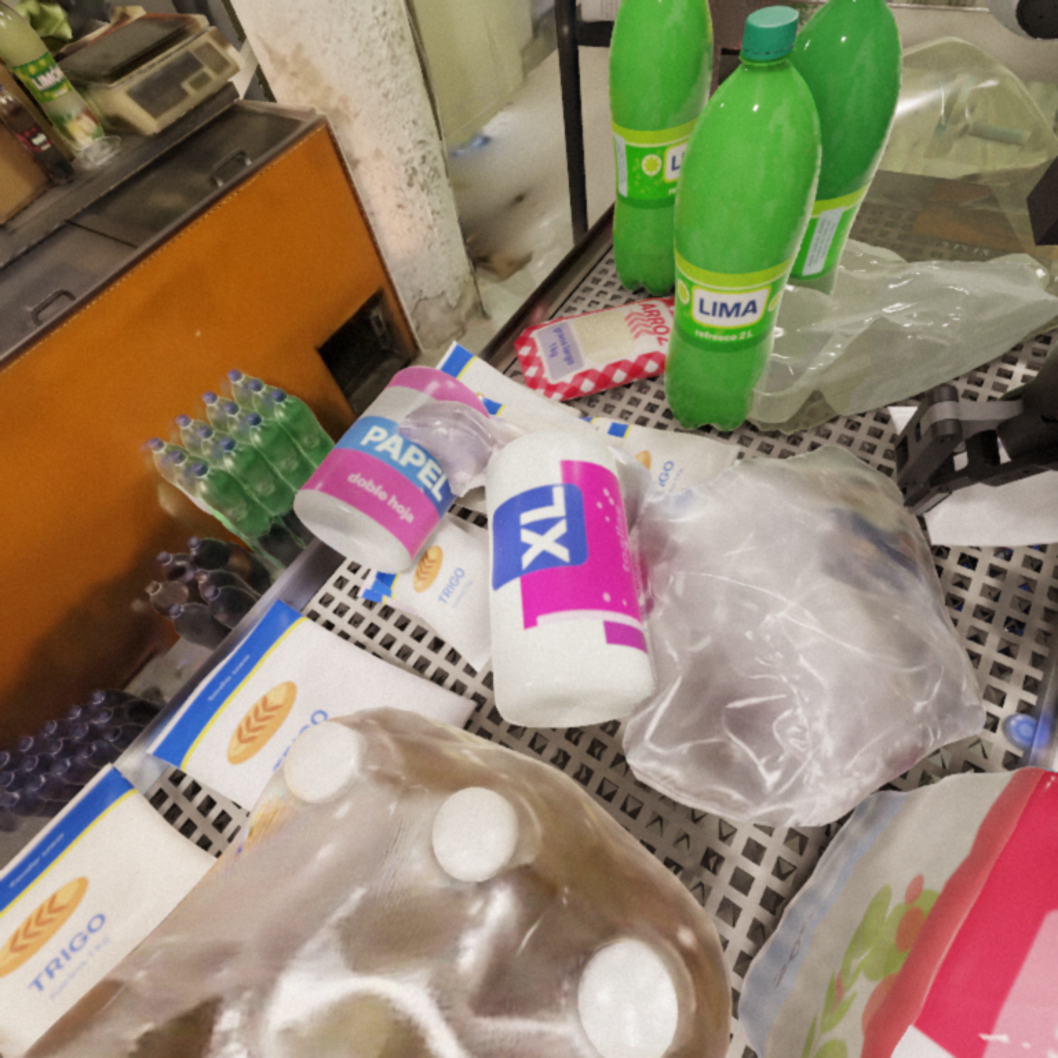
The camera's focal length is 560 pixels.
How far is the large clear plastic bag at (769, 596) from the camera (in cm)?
42.6
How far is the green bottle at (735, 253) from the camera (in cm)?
43.4
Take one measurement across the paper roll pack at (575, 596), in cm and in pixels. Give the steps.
True size ≈ 24.0 cm
Endpoints: (513, 420), (618, 717)
Apparent size = √((618 - 513)² + (717 - 420)²) = 315 px
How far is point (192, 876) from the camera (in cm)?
42.3
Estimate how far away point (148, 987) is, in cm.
21.2
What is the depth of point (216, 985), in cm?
21.3
